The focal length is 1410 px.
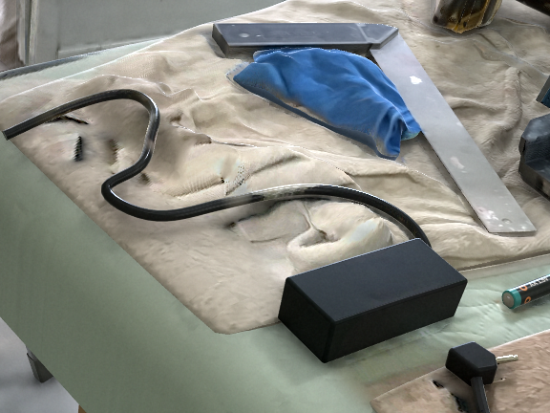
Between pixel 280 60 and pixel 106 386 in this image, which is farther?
pixel 280 60

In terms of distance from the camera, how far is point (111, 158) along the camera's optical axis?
109.4 cm

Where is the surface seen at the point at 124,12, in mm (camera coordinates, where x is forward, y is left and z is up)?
(2608, 278, 357)

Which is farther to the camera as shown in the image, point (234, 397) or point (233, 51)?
point (233, 51)

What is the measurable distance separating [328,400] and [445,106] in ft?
1.33

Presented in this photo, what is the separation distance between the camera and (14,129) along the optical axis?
1.07 metres

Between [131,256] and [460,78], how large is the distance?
413 mm

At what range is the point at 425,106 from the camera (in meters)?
1.22

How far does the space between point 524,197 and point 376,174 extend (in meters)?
0.12

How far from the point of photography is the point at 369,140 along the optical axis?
1.15 m

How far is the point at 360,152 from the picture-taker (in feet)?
3.75

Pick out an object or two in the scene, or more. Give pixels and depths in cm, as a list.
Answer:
- steel try square (413, 76): 126.5 cm
- blue cloth (357, 101): 117.2 cm
- black charger block (377, 286): 95.1 cm

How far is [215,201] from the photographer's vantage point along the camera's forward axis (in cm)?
103.0

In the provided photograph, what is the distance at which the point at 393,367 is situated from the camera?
0.94 metres

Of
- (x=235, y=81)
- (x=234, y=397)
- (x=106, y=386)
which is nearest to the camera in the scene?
(x=234, y=397)

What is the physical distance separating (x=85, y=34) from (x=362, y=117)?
1.51 metres

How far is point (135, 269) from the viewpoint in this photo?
1000mm

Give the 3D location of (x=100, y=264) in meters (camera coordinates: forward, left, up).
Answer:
(1.015, 0.125, -0.041)
